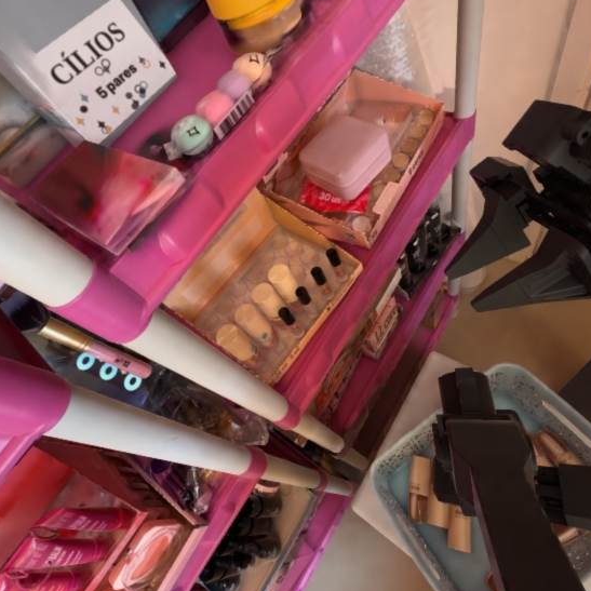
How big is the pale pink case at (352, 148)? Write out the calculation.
Physical span ≈ 11.5 cm
Edge pixels: (318, 185), (375, 124)
Apparent span = √((375 − 318)² + (185 − 124)²) = 83 px
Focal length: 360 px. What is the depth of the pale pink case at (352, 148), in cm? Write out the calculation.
Depth = focal length × physical span / apparent span = 360 × 11.5 / 83 = 49.9 cm
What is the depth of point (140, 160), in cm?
21.1
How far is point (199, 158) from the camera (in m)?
0.225
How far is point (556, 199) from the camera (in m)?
0.280
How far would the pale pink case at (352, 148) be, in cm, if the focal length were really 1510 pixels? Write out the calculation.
Depth = focal length × physical span / apparent span = 1510 × 11.5 / 83 = 209.2 cm
